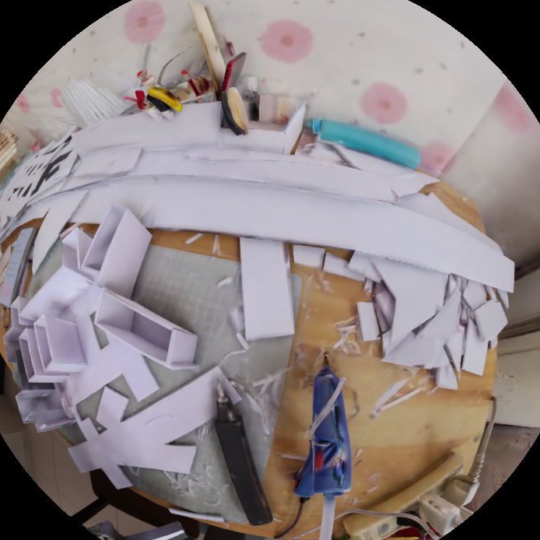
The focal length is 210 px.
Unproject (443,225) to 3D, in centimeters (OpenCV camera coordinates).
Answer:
(23.8, -6.4, 22.3)

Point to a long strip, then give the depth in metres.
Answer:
(244, 168), 0.231 metres

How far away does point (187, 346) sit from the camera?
0.163 m

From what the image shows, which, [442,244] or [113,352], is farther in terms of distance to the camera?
[442,244]

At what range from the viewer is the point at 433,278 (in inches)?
8.34

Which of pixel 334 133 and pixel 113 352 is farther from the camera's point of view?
pixel 334 133

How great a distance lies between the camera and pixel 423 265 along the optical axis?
0.702ft

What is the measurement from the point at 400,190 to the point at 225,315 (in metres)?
0.275

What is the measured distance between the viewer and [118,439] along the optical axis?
14.0 cm

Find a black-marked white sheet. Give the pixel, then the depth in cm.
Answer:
[61, 162], 27.2 cm

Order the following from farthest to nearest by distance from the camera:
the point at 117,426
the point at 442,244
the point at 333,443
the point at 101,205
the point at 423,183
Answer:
the point at 423,183 > the point at 101,205 > the point at 442,244 > the point at 117,426 > the point at 333,443

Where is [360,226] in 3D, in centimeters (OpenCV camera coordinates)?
(10.1, -4.9, 22.2)

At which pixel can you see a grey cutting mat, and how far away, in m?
[180,299], 0.208 m

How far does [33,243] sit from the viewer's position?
0.223 metres

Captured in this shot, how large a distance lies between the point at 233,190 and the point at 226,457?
0.275m

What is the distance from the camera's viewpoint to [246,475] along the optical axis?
0.127m

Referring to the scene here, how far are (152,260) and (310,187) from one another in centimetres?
19.7

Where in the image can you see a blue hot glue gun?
[335,465]

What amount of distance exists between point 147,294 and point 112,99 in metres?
0.347

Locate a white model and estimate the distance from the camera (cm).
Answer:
(81,366), 16.2 cm

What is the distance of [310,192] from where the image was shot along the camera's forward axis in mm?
230

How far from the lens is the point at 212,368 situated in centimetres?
18.0
